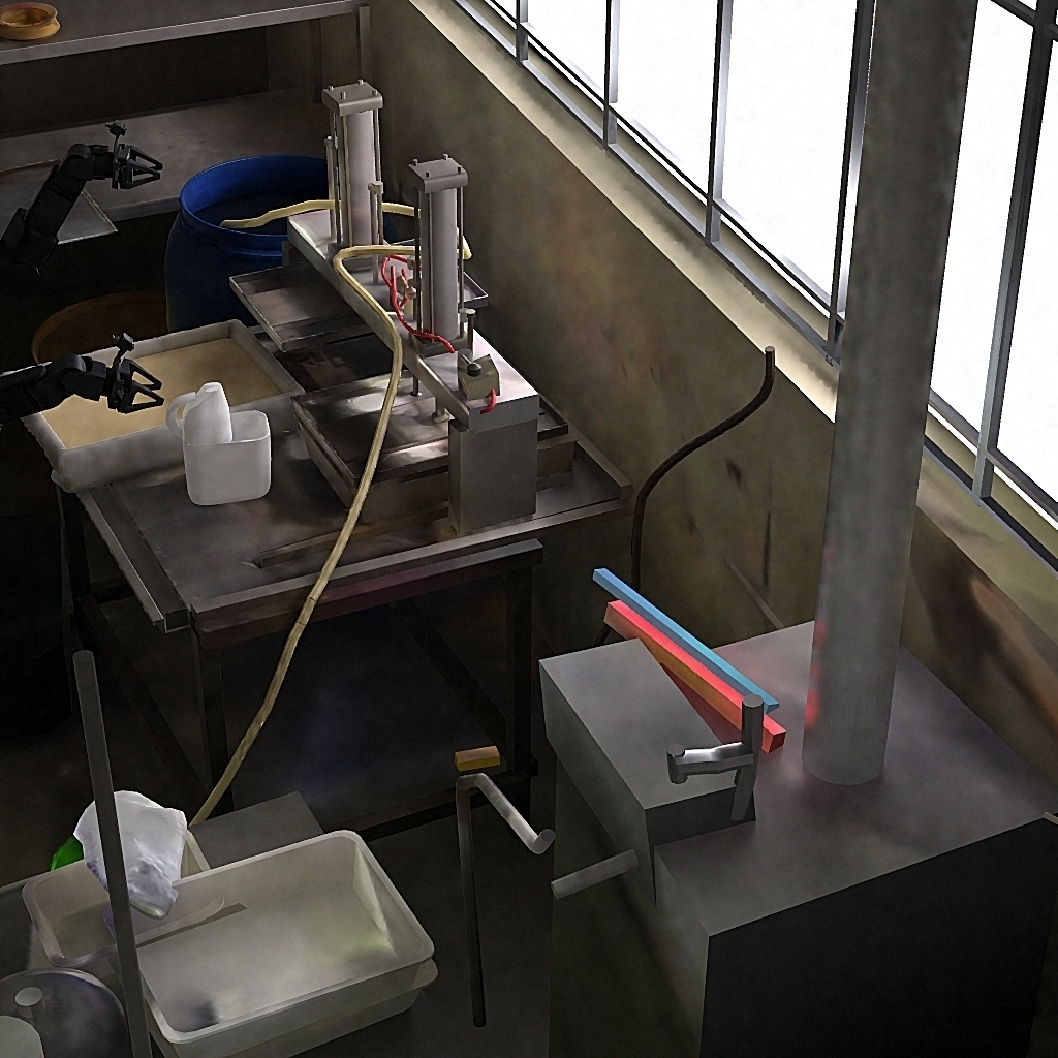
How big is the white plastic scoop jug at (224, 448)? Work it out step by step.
Actual size ≈ 25.2 cm
Edge pixels: (205, 384), (241, 500)
Size in pixels = √((241 − 205)² + (500 − 384)²) = 121 px
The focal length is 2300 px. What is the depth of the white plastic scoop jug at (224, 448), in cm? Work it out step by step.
Depth = focal length × actual size / size in pixels = 2300 × 25.2 / 121 = 479.0 cm
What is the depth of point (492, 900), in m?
4.802
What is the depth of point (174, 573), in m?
4.388
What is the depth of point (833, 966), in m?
3.309
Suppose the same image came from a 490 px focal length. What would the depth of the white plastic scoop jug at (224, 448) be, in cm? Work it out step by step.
Depth = focal length × actual size / size in pixels = 490 × 25.2 / 121 = 102.0 cm
